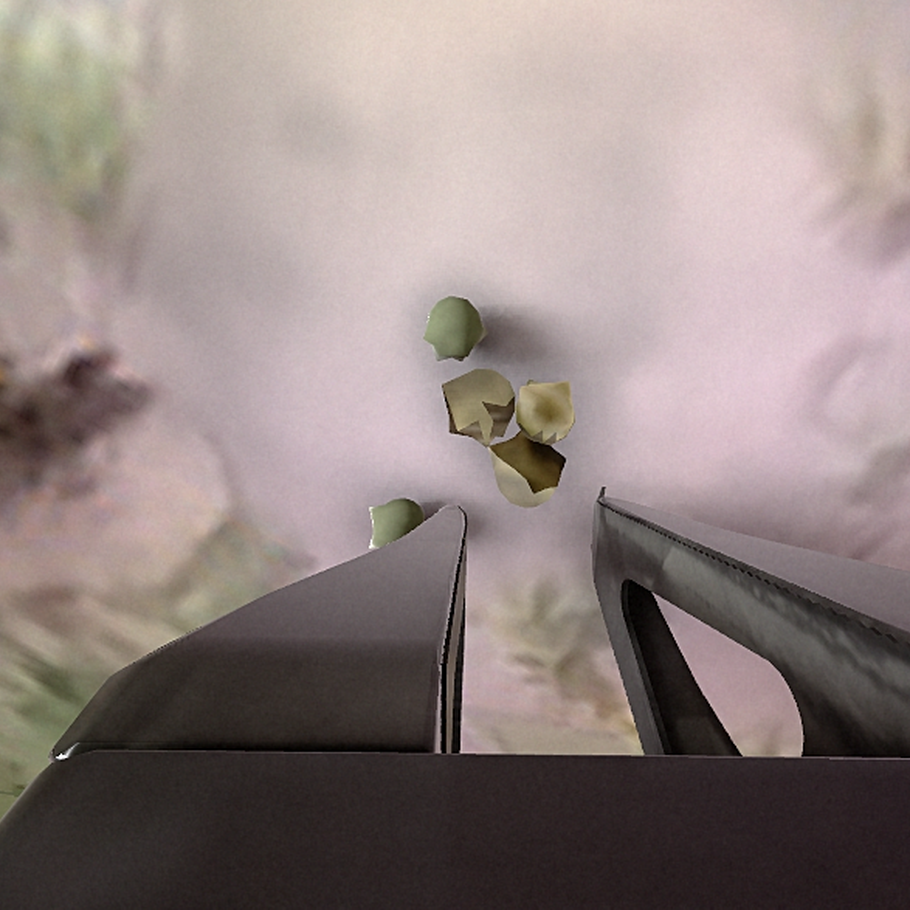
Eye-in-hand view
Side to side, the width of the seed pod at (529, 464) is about 1.6cm.
